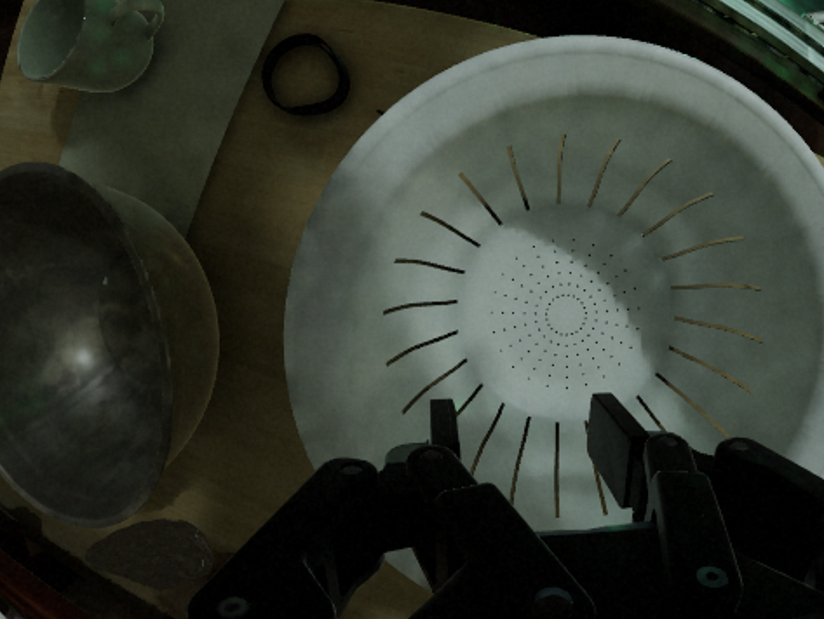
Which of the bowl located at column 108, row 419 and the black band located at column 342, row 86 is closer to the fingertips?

The black band

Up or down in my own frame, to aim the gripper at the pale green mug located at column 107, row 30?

Up

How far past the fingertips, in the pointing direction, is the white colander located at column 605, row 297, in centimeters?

17.9 centimetres

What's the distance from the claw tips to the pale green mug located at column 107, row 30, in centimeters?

38.3 centimetres

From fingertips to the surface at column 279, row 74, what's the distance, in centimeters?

32.3 centimetres

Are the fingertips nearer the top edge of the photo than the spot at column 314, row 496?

Yes

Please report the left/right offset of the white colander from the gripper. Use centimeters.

9.1 centimetres right

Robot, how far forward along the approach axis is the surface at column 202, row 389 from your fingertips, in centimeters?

14.7 centimetres

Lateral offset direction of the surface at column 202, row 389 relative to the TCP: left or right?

Left

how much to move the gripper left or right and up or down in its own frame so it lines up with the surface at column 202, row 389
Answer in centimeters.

17.4 centimetres left, 4.7 centimetres down

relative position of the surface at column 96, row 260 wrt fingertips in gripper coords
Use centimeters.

31.8 centimetres left, 3.3 centimetres up, 25.1 centimetres forward

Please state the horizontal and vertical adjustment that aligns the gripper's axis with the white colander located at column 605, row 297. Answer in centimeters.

9.1 centimetres right, 1.0 centimetres up

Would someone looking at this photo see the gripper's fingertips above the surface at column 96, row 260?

No

